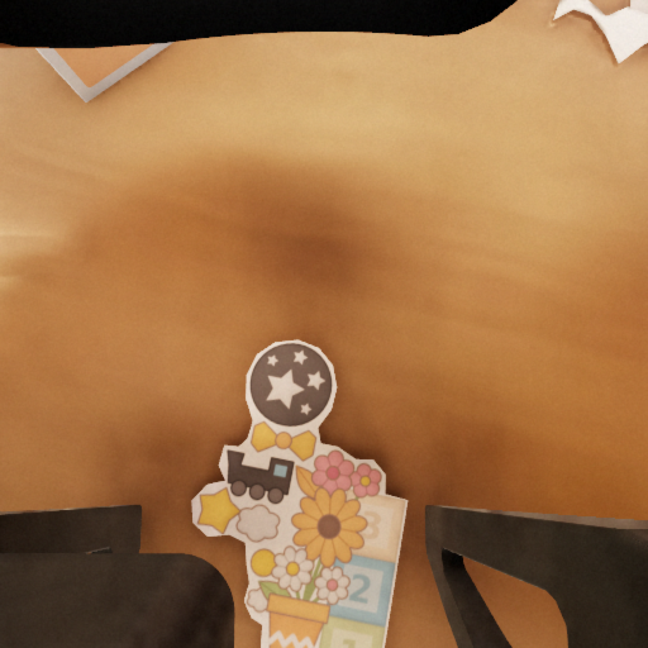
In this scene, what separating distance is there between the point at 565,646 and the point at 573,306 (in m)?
0.12

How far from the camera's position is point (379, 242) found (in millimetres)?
127

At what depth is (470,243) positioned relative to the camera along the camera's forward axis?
127 mm

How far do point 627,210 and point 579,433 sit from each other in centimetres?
8.6

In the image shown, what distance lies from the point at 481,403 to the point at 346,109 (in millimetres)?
123

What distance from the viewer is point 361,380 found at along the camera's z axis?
0.12 m

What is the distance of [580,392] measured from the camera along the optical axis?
0.398 feet

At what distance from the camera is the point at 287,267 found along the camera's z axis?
0.413 feet

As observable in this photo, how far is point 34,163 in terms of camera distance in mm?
130

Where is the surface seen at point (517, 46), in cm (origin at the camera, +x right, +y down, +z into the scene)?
(7.8, -11.2, 13.6)

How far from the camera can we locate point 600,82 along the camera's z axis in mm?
134

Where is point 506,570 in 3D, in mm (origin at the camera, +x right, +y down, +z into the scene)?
(34, 45, 62)

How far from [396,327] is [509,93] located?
0.10 metres

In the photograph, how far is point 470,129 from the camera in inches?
5.19
